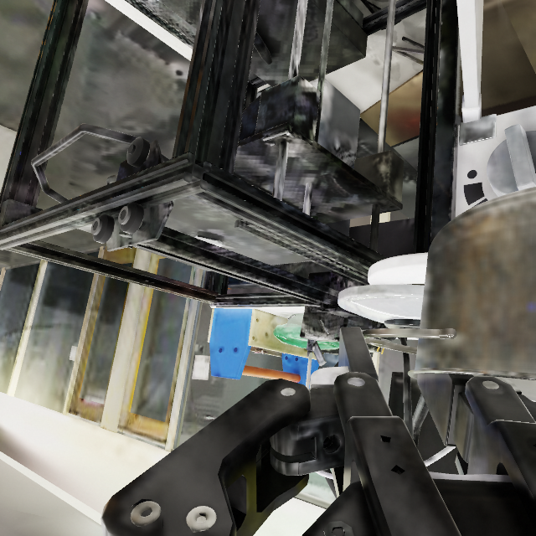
How far is the oven door at <467, 30> from where the fingertips are?
16.8 centimeters.
